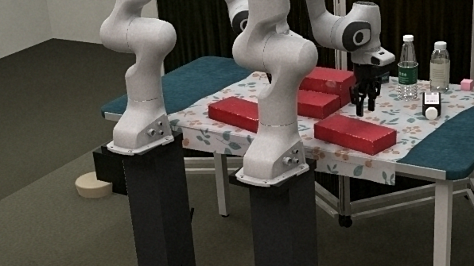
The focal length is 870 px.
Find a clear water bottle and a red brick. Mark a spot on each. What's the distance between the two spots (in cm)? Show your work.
Clear water bottle: pixel (410, 88), depth ≈ 296.7 cm
Red brick: pixel (330, 132), depth ≈ 268.9 cm
Gap in the image plane ≈ 34.4 cm
Depth gap = 296.7 − 268.9 = 27.8 cm
Distance = √(gap in the image plane² + depth gap²) = √(34.4² + 27.8²) = 44.2 cm
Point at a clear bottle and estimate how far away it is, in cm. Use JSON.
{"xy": [436, 79], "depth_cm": 301.5}
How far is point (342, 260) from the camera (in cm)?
347.3
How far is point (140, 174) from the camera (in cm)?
281.2
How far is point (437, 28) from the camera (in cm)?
348.4
